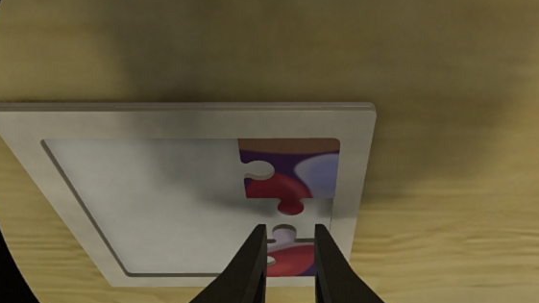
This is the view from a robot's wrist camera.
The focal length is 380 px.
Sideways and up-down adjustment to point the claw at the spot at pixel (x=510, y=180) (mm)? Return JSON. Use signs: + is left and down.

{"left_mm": -78, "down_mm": -17}

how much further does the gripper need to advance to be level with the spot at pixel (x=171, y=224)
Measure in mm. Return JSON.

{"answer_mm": 13}

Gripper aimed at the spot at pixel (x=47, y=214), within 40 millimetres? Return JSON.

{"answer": false}

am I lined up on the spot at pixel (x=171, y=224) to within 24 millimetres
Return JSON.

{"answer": false}

